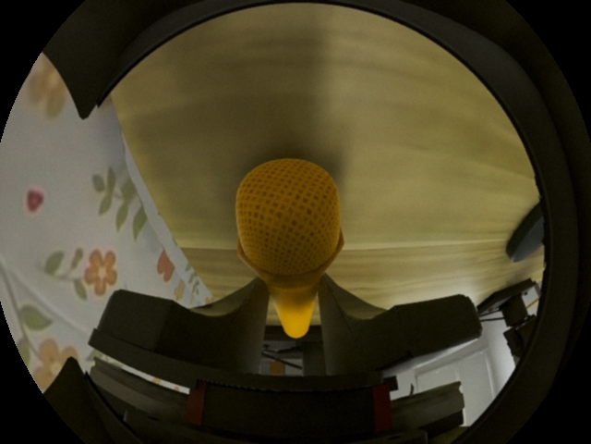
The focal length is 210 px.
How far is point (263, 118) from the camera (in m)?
0.083
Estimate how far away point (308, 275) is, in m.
0.082
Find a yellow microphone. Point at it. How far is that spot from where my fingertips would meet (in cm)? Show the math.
Where the fingertips would meet: at (293, 267), depth: about 14.2 cm
Yellow microphone: at (309, 240), depth: about 7.1 cm
Ahead = object depth - fingertip depth = 7.1 - 14.2 = -7.1 cm
Right of the fingertips: about 0.6 cm
Down from the fingertips: about -2.5 cm
Distance = sqrt(ahead^2 + right^2 + down^2) = sqrt((-7.1)^2 + 0.6^2 + (-2.5)^2) = 7.6 cm
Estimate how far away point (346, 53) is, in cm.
6.2
